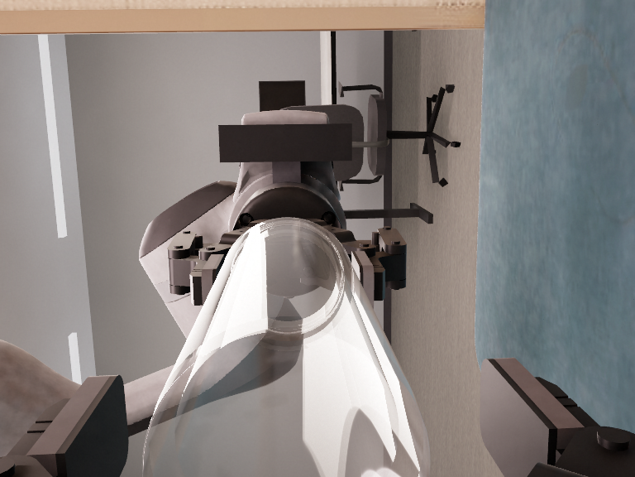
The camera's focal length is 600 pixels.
> Which of pixel (x=568, y=434) and pixel (x=262, y=179) is at the front, depth-wise?
A) pixel (x=262, y=179) B) pixel (x=568, y=434)
B
> camera to pixel (x=567, y=10) distance pls
A) 5.9 inches B) 22.7 inches C) 11.5 inches D) 3.0 inches
B
> does pixel (x=116, y=378) sit closer to the lens than pixel (x=315, y=151) does
A) No B) Yes
B
> From the camera, how far is pixel (x=187, y=27)?
A) 33.1 inches B) 23.5 inches
A
> Find the depth of pixel (x=565, y=257).
A) 23.5 inches B) 14.7 inches
A
> How far apart are pixel (x=567, y=10) and pixel (x=565, y=257) in real space, point to point?
A) 5.1 inches B) 9.4 inches C) 2.7 inches
B
